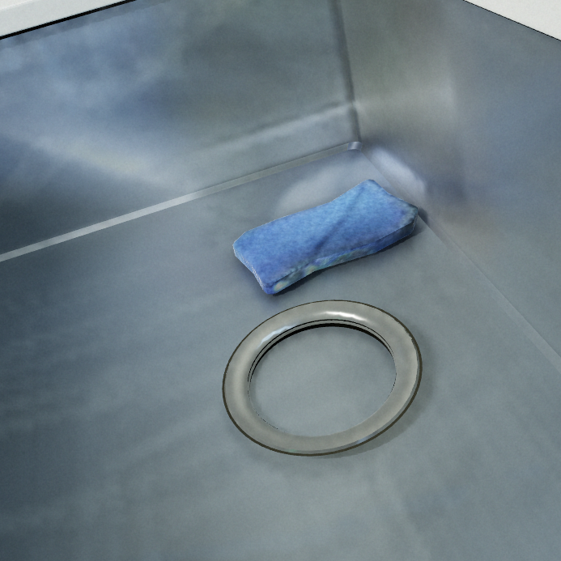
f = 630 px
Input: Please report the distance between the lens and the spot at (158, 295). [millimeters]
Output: The z-distance from the camera to the spot at (158, 295) is 473 mm.
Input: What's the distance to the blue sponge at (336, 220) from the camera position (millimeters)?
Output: The photo places the blue sponge at (336, 220) at a depth of 474 mm.
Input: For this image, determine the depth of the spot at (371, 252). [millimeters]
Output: The spot at (371, 252) is at a depth of 452 mm.
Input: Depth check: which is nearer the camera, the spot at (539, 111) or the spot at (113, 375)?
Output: Of the spot at (539, 111) and the spot at (113, 375), nearest the camera position is the spot at (539, 111).
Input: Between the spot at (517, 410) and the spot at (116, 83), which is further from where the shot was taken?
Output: Between the spot at (517, 410) and the spot at (116, 83), the one that lies farther from the camera is the spot at (116, 83).
